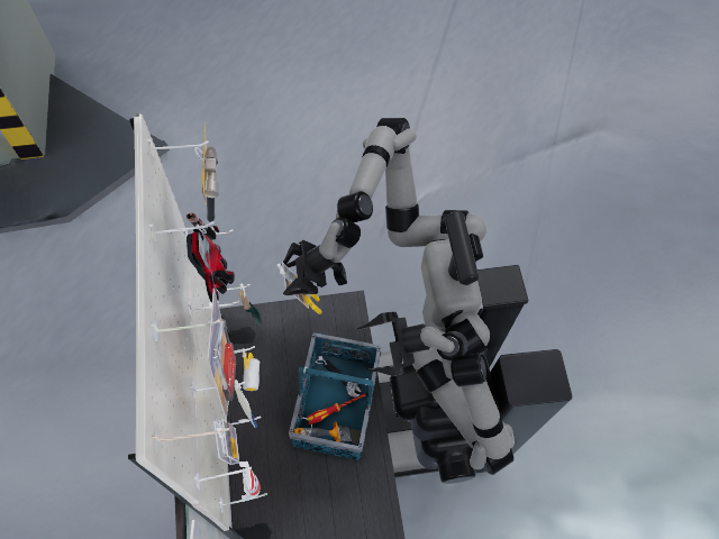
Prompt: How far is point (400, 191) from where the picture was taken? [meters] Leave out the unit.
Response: 1.80

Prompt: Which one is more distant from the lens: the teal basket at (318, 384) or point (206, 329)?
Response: teal basket at (318, 384)

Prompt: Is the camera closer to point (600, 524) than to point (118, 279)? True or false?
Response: true

